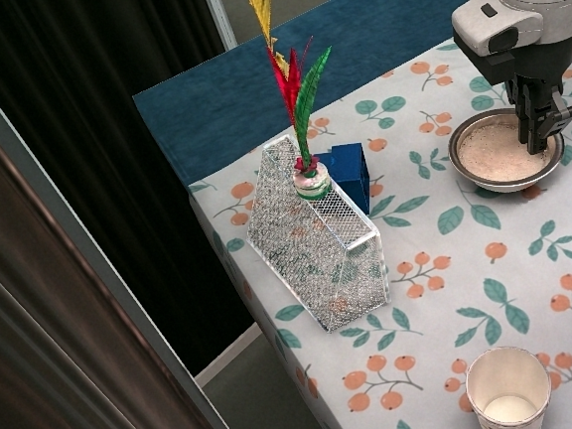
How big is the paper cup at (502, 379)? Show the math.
Real span ≈ 7.2 cm
Edge pixels: (478, 355), (538, 414)
Span in the image = √((538 - 478)² + (414 - 355)²) = 84 px
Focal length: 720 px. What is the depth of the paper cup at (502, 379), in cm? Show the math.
Depth = focal length × real span / span in the image = 720 × 7.2 / 84 = 61.7 cm
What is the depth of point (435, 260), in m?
0.818
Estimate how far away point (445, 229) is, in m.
0.845
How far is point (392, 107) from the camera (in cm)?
100.3
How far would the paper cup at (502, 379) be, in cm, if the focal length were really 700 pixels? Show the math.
Depth = focal length × real span / span in the image = 700 × 7.2 / 84 = 60.0 cm
